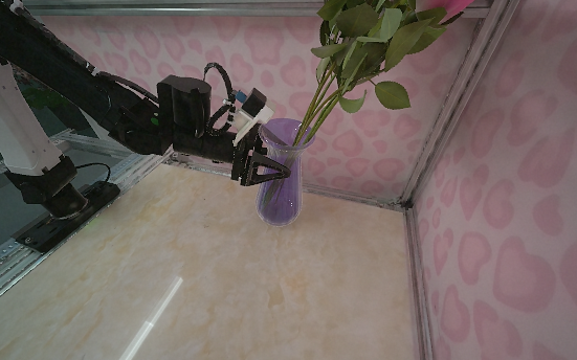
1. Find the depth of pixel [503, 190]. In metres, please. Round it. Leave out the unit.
0.27
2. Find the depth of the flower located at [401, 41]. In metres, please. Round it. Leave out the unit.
0.18
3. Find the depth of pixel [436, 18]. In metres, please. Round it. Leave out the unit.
0.16
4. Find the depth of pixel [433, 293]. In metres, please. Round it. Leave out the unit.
0.38
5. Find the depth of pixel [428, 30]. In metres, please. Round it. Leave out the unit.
0.21
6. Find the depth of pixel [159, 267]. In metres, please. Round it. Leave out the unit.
0.44
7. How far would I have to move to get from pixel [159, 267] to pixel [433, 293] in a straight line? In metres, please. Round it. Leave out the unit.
0.51
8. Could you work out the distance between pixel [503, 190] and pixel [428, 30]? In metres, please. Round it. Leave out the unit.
0.21
